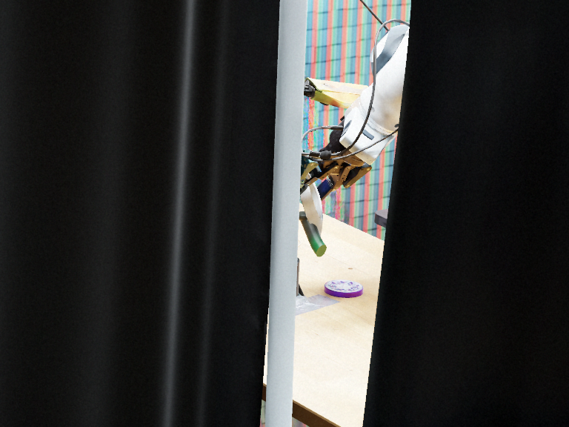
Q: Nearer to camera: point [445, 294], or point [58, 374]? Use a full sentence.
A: Between point [445, 294] and point [58, 374], the lens is nearest to point [58, 374].
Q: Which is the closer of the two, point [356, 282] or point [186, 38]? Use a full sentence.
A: The nearer to the camera, of point [356, 282] and point [186, 38], is point [186, 38].
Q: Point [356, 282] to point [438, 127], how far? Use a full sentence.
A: Point [356, 282] and point [438, 127] are 0.88m apart.
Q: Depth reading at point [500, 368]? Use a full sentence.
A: The depth at point [500, 368] is 3.18m.
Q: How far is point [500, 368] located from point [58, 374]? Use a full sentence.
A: Going straight from point [500, 368] to point [58, 374] covers 0.83m.
